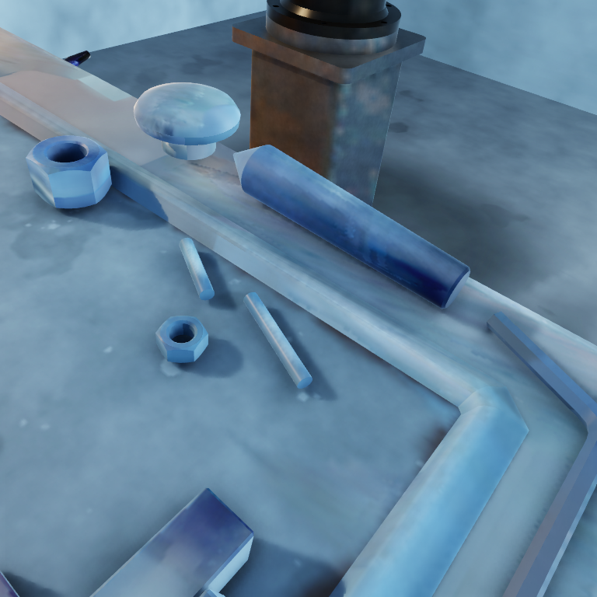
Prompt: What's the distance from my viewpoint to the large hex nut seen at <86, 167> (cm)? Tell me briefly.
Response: About 18.8 centimeters.

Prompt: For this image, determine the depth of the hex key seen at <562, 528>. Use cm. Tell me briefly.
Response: About 12.7 centimeters from the camera.

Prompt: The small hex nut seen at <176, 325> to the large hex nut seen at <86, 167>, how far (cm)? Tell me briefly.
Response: It comes to 7.3 centimeters.

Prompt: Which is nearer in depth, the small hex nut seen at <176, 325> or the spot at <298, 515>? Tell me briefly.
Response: The spot at <298, 515> is the nearer one.

